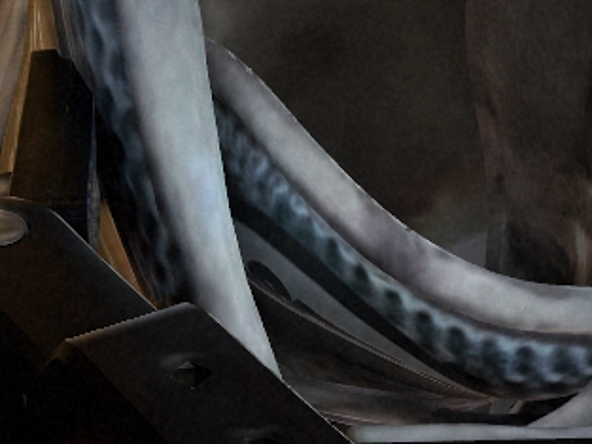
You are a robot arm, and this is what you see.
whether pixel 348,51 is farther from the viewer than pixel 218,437 Yep
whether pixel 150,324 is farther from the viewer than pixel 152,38 Nope
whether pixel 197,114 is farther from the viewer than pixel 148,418 Yep
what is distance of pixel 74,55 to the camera From where the picture was taken, pixel 74,55 is about 14.9 centimeters away.
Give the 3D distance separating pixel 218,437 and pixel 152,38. The vector from pixel 218,437 to pixel 152,38 has a length of 5.6 centimeters.
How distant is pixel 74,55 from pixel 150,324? Measured point to point, pixel 150,324 and pixel 74,55 are 5.7 centimeters apart.
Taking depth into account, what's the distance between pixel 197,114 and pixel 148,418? The estimated distance from pixel 148,418 to pixel 197,114 is 5.3 centimeters.
